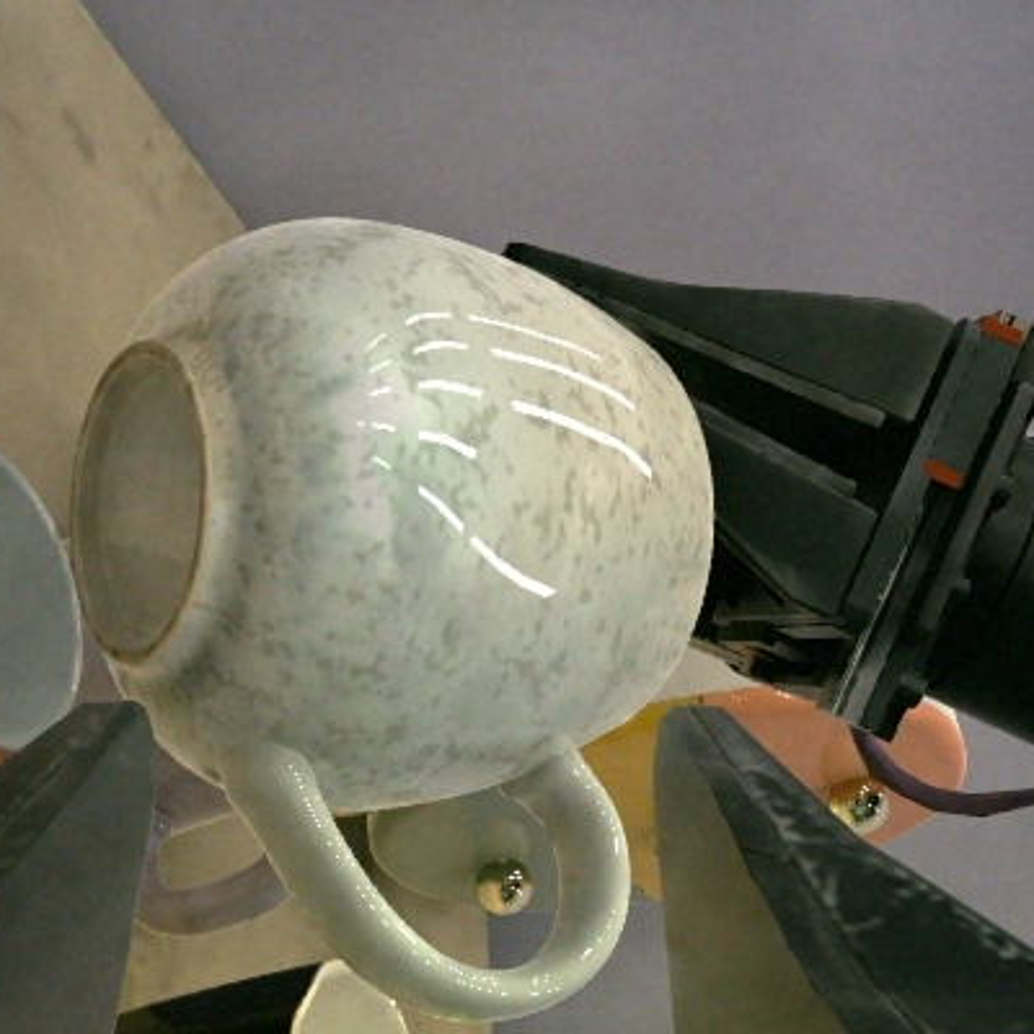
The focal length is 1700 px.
**Question:** To pick up the speckled white cup located at x=394, y=528, how wide is it across in centimetres? No need to be exact. Just the number.
**Answer:** 10

**Question:** Give me the depth of the speckled white cup located at x=394, y=528. I need it in centimetres. No need to be exact. Just the number.
**Answer:** 24

